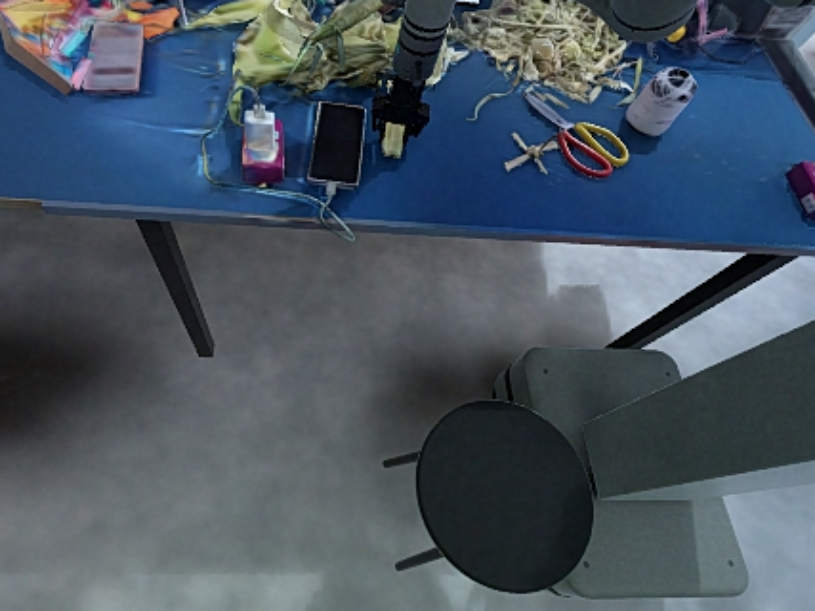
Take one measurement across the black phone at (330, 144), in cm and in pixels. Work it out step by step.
True size: about 7.8 cm
Edge pixels: (313, 142), (362, 149)
Size in the image = sqrt((362 - 313)^2 + (149 - 142)^2) = 49 px
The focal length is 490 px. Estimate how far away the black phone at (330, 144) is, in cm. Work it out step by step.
Distance = focal length * true size / size in the image = 490 * 7.8 / 49 = 78.0 cm
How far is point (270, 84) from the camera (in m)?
0.84
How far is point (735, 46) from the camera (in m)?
1.02
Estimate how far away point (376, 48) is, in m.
0.77
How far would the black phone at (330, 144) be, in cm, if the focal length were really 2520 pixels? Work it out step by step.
Distance = focal length * true size / size in the image = 2520 * 7.8 / 49 = 401.1 cm
